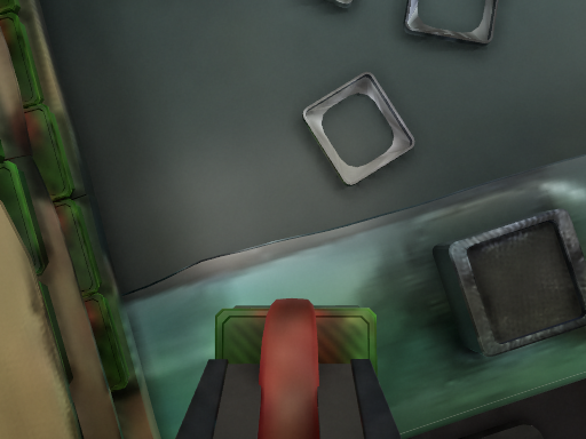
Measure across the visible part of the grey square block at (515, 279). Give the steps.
True size ≈ 5.5 cm
Opposite edges: (498, 224), (536, 341)
Size in pixels = sqrt((536 - 498)^2 + (341 - 224)^2) = 123 px
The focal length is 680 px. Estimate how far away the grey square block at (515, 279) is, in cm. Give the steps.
Depth = focal length * true size / size in pixels = 680 * 5.5 / 123 = 30.4 cm
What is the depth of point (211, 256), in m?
0.34
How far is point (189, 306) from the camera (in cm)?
33.2
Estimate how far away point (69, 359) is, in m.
0.26
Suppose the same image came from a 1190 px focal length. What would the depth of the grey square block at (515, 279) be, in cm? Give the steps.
Depth = focal length * true size / size in pixels = 1190 * 5.5 / 123 = 53.2 cm
